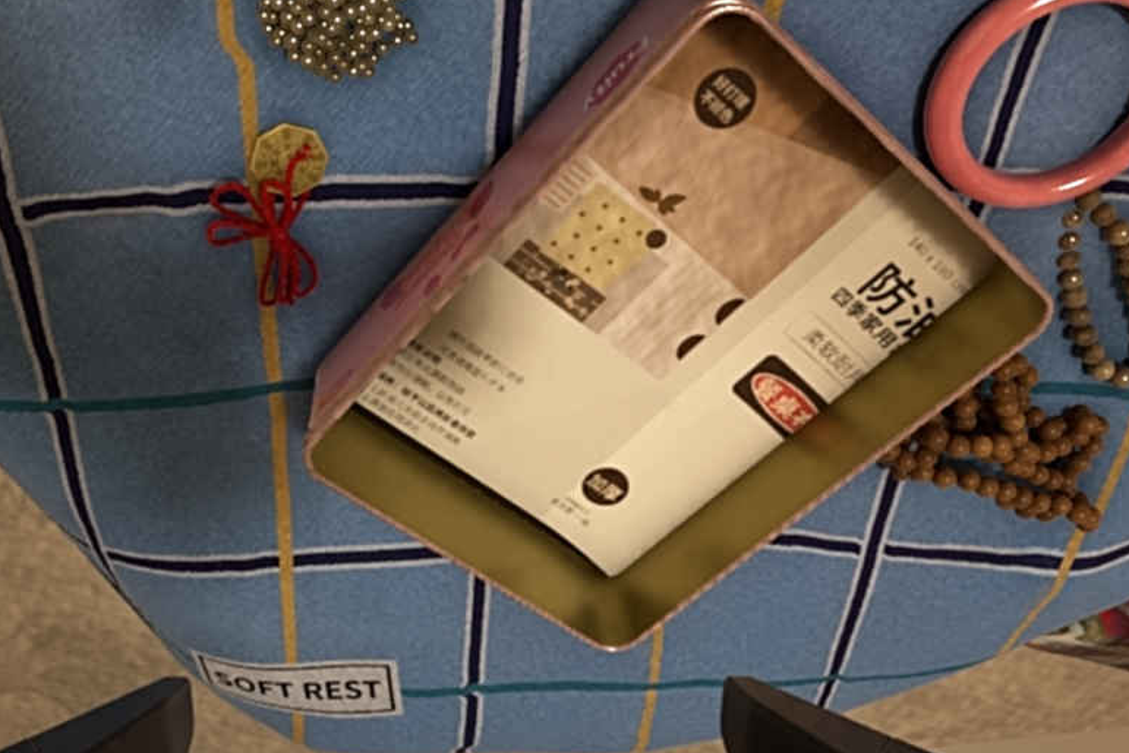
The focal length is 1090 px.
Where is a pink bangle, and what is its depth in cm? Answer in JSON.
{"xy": [945, 109], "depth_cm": 33.8}
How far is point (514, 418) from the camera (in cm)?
41.2
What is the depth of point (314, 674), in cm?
48.6
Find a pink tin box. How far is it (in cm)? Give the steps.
Pixel: (942, 371)
Edges: (477, 184), (812, 508)
Size in the image = sqrt((812 - 477)^2 + (508 - 184)^2) = 466 px
Physical size ≈ 16.4 cm
Depth = focal length * physical size / size in the image = 1090 * 16.4 / 466 = 38.4 cm
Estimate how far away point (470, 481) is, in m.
0.431
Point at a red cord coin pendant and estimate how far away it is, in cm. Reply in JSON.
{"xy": [289, 166], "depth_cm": 34.6}
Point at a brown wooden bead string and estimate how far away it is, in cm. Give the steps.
Pixel: (1009, 413)
Edges: (985, 498), (1027, 359)
Size in the image = sqrt((1027 - 985)^2 + (498 - 359)^2) = 145 px
Physical size ≈ 5.3 cm
Depth = focal length * physical size / size in the image = 1090 * 5.3 / 145 = 39.8 cm
